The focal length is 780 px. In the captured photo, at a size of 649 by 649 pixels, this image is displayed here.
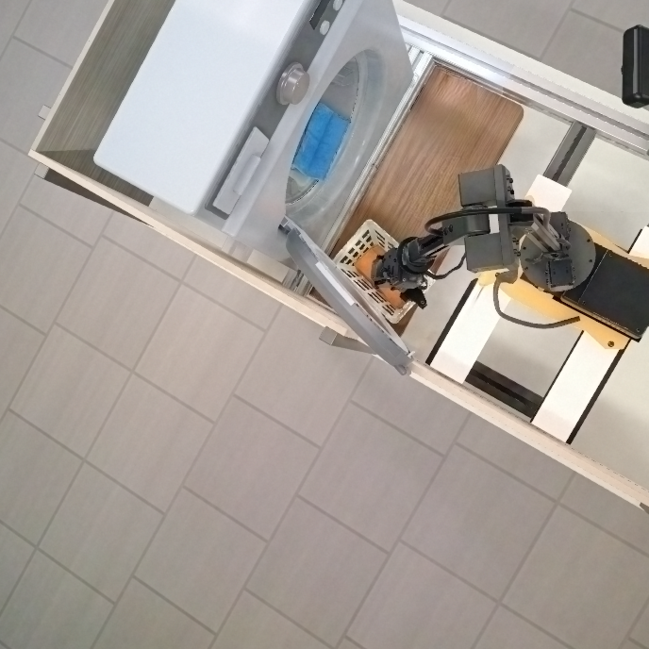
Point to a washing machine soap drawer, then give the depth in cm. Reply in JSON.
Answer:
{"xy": [256, 147], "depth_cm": 90.3}

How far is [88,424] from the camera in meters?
2.346

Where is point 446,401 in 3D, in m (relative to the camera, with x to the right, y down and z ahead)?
(0.331, 0.208, 2.108)

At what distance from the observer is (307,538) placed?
216.8cm

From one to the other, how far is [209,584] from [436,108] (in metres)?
1.528

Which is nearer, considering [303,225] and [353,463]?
[303,225]

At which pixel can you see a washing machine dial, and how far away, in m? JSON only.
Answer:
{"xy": [297, 78], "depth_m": 0.879}

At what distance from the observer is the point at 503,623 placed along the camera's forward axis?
2033mm

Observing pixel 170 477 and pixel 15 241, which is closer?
pixel 170 477

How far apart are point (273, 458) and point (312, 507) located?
0.174 meters

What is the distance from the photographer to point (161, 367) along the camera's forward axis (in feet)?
7.564

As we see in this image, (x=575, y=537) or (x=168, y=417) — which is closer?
(x=575, y=537)

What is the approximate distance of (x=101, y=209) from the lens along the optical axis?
2.388 m

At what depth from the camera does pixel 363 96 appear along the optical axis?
3.891ft

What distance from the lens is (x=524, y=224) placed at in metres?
0.784

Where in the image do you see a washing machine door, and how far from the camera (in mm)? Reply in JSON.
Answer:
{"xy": [368, 330], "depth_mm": 967}

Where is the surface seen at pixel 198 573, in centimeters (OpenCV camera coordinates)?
(-36.0, 71.2, 223.4)

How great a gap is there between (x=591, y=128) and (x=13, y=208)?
187.3 cm

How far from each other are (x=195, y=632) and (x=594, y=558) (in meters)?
1.119

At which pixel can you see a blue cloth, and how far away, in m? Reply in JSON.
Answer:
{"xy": [325, 147], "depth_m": 1.202}

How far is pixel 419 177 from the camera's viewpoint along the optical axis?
4.230 ft
